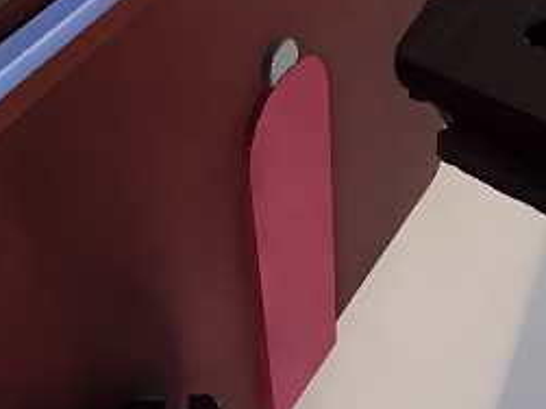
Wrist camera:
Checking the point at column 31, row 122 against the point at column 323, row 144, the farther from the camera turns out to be the point at column 323, row 144.
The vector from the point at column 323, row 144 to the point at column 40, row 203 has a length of 52 millimeters.
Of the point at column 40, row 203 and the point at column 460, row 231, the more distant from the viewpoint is the point at column 460, row 231.
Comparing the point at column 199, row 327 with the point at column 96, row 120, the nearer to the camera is the point at column 96, row 120.
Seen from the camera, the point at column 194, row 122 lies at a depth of 93 millimeters.
